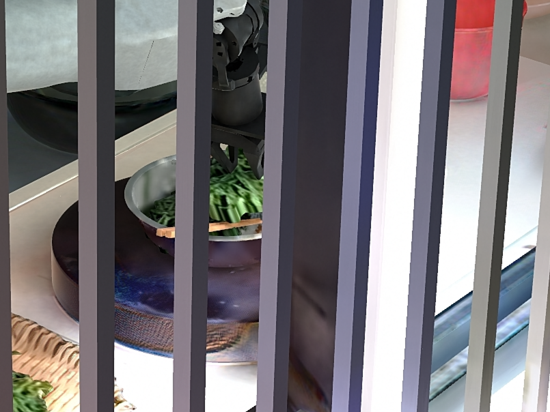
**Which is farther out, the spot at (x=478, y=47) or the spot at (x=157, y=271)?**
spot at (x=478, y=47)

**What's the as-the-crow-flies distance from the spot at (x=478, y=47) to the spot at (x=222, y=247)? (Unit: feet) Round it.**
2

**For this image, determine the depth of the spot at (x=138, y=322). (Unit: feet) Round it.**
9

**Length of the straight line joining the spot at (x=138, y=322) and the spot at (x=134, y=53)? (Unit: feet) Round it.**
1

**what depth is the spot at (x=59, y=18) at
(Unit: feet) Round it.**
9

